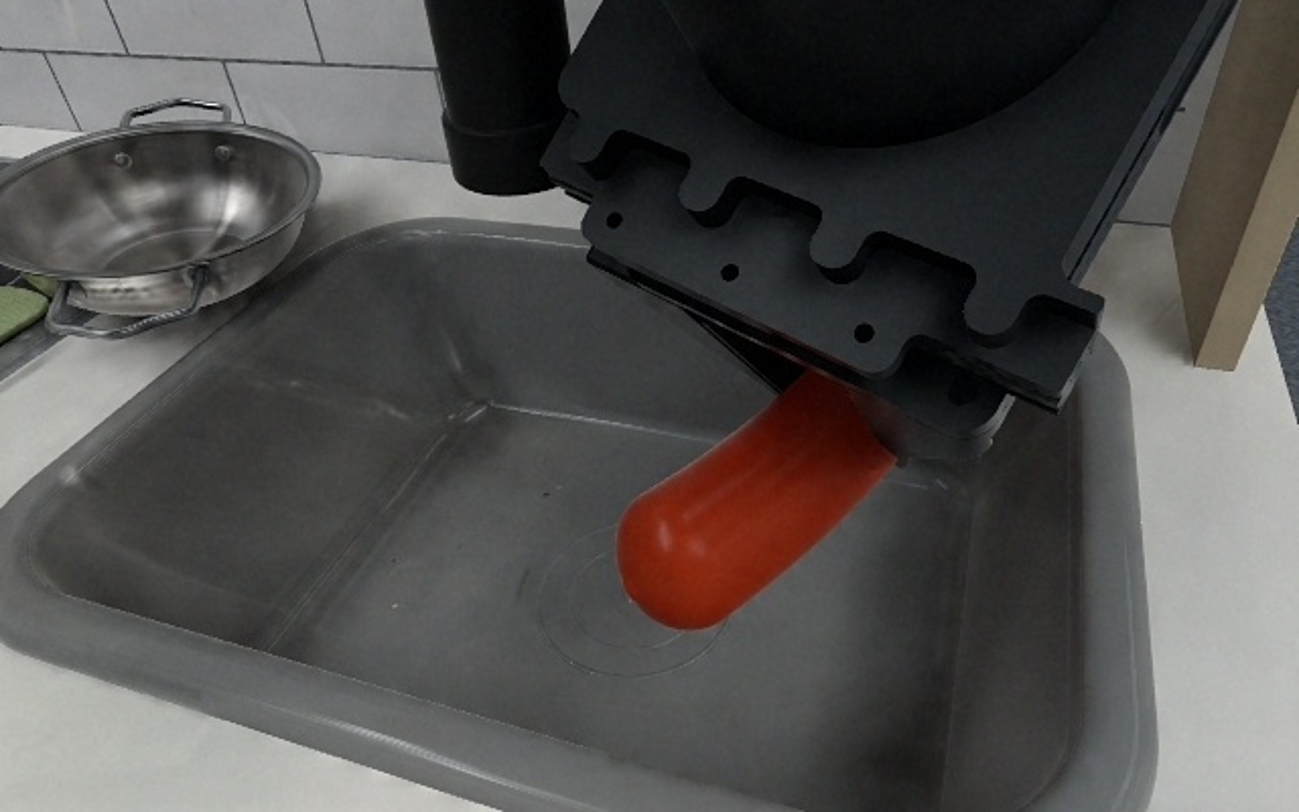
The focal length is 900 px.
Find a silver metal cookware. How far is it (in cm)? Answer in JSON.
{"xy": [90, 201], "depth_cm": 30.3}
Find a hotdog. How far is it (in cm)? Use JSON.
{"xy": [808, 478], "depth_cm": 16.3}
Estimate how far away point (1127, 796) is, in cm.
13.7
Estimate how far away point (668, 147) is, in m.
0.12
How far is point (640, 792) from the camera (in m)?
0.14
